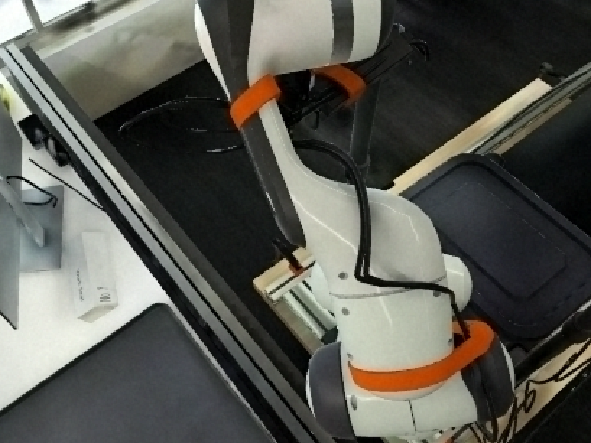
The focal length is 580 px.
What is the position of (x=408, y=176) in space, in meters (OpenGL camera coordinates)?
(0.296, 0.119, -1.547)

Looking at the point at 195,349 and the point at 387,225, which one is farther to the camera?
the point at 195,349

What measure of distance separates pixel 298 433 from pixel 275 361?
18.9 cm

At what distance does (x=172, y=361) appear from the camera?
126.3 cm

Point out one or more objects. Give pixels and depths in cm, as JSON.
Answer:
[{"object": "monitor", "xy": [7, 227], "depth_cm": 120.6}, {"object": "long white block", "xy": [83, 253], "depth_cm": 137.3}]

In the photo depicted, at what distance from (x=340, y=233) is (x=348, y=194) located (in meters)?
0.036

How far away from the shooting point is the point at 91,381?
4.054ft

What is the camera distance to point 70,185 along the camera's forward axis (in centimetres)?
150.3

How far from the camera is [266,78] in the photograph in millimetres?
502

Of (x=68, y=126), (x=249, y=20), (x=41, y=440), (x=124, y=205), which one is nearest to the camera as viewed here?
(x=249, y=20)

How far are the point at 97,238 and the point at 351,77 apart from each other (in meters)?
0.982

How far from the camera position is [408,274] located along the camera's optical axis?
1.652 ft

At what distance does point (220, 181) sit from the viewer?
8.001ft

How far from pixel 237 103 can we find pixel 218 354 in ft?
3.890

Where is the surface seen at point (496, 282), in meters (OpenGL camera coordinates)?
(0.382, -0.115, -1.129)

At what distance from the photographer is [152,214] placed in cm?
167.7

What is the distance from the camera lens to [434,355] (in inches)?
20.32

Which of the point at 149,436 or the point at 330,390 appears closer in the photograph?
the point at 330,390
